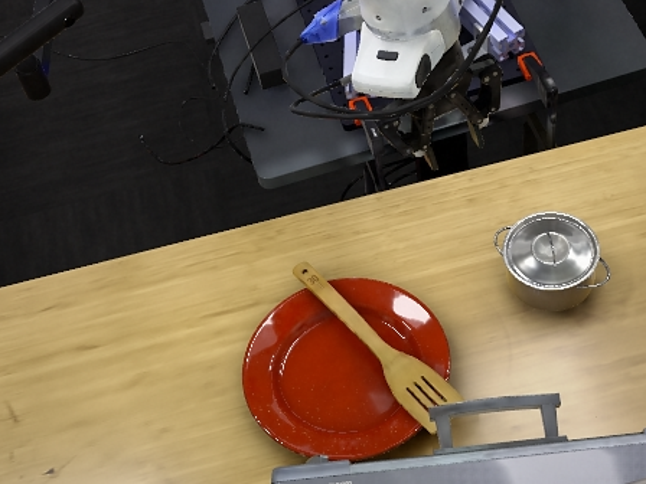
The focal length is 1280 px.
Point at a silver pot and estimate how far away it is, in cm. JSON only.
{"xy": [555, 303], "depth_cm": 159.5}
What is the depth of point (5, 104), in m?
2.905
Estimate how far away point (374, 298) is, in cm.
163.2
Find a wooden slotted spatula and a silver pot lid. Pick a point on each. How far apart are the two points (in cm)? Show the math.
Wooden slotted spatula: at (401, 379), depth ≈ 153.9 cm
Silver pot lid: at (567, 245), depth ≈ 160.1 cm
Difference across the image ≈ 26.2 cm
Depth difference = 160.1 - 153.9 = 6.2 cm
Total distance = sqrt(difference across the image^2 + depth difference^2) = sqrt(26.2^2 + 6.2^2) = 26.9 cm
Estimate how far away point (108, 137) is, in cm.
281.4
